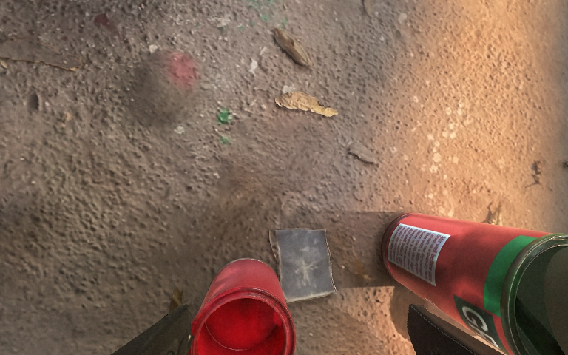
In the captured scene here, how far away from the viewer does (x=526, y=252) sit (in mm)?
112

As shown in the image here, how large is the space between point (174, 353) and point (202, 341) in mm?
127

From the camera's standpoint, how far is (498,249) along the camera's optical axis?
4.89 inches

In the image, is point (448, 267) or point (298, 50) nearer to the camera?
point (448, 267)

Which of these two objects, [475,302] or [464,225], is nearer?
[475,302]

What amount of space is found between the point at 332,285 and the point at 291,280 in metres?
0.046

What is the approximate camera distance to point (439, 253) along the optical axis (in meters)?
0.155

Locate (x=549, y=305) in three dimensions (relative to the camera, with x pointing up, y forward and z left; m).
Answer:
(-0.069, 0.100, -0.144)

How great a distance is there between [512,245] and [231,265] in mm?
220

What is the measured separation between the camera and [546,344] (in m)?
0.111

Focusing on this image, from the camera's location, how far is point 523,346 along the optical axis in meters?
0.109

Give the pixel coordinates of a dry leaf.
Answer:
(297,97)

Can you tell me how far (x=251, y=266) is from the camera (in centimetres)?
18.3

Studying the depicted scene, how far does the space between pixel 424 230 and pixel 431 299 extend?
2.35 inches

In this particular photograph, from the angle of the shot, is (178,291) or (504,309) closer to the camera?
(504,309)

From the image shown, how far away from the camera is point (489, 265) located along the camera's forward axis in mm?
122

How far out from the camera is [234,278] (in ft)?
0.517

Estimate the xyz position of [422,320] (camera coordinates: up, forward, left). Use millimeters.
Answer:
(-53, 69, -51)
